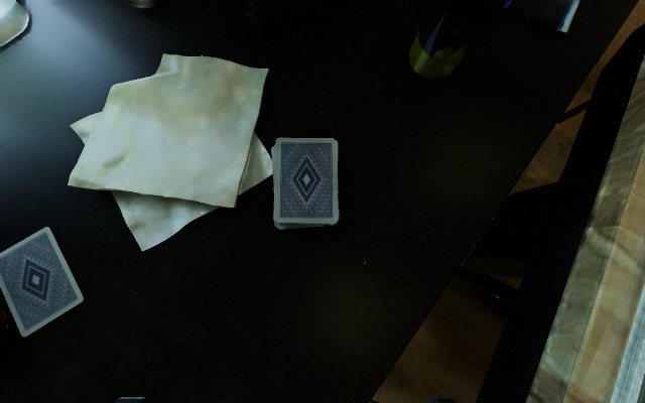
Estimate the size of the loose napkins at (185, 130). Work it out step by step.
Real span ≈ 17.1 cm
Endpoints: (100, 112), (250, 144)
Span in pixels = √((250 − 100)² + (144 − 112)²) = 153 px
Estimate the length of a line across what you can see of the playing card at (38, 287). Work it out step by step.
Real span ≈ 8.8 cm
Endpoints: (16, 243), (54, 319)
Span in pixels = √((54 − 16)² + (319 − 243)²) = 85 px
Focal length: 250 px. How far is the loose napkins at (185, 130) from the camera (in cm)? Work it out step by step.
Distance = focal length × real span ÷ span in pixels = 250 × 17.1 ÷ 153 = 27.9 cm
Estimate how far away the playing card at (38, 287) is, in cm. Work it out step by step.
Distance = focal length × real span ÷ span in pixels = 250 × 8.8 ÷ 85 = 25.9 cm
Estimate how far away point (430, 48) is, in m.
0.255
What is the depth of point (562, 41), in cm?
30.7
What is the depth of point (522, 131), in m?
0.286
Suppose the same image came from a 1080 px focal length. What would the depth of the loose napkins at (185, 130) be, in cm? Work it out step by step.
Distance = focal length × real span ÷ span in pixels = 1080 × 17.1 ÷ 153 = 120.7 cm
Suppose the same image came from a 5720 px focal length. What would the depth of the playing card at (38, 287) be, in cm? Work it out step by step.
Distance = focal length × real span ÷ span in pixels = 5720 × 8.8 ÷ 85 = 592.2 cm
